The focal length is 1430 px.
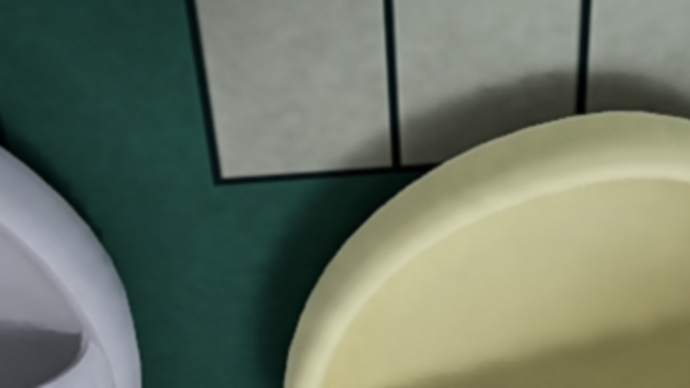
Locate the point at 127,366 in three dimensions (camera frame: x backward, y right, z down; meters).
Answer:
(-0.246, -0.037, 0.030)

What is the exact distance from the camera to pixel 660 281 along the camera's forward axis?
24.3 cm

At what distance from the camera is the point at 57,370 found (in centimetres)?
25.2

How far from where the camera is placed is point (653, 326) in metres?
0.251

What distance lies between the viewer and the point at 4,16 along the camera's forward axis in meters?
0.224

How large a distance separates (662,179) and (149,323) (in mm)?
101

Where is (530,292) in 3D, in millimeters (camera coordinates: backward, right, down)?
(-244, 31, 17)

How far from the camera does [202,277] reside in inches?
10.34

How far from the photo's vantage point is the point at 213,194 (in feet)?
0.819

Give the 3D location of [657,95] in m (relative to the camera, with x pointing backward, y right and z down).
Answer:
(-0.239, 0.051, -0.016)

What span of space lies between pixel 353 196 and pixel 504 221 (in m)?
0.032

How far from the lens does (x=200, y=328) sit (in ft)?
0.890

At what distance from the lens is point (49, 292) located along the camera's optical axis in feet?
0.773

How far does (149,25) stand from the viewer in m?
0.226

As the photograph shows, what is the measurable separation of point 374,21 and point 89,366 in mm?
74
